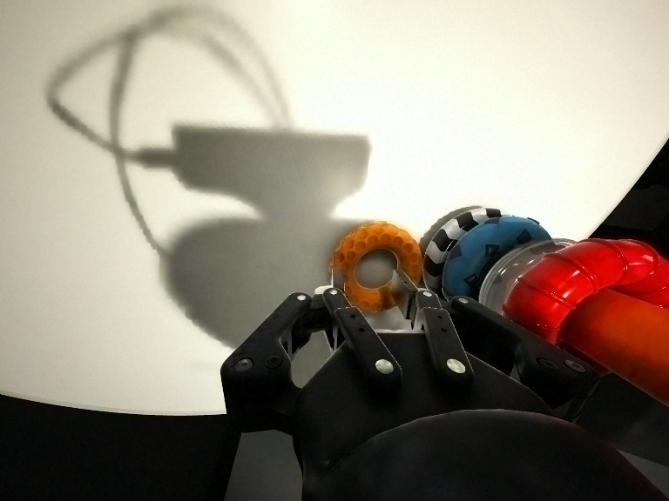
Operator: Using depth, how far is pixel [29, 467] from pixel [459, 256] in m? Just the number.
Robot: 1.135
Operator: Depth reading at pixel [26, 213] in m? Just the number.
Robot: 0.163
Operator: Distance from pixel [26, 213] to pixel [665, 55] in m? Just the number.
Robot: 0.541
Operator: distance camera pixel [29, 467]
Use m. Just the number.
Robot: 0.563
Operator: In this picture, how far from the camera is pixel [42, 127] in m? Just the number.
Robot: 0.149
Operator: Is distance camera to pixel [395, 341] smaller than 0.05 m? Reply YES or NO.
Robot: NO
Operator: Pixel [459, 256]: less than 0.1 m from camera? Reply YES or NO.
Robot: NO
